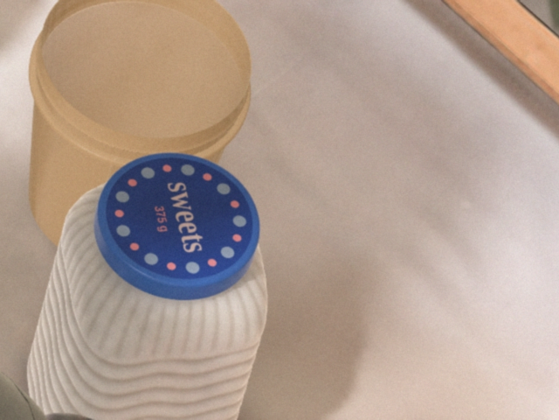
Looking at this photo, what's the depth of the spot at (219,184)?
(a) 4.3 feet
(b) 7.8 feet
a
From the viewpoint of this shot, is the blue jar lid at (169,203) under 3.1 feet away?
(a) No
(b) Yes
a
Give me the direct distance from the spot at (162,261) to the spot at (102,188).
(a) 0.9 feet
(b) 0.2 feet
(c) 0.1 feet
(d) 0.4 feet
b
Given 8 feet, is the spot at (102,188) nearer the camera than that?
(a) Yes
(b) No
a
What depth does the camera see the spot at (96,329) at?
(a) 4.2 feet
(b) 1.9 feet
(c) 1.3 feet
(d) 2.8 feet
a
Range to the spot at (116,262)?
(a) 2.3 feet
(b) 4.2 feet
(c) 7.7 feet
b
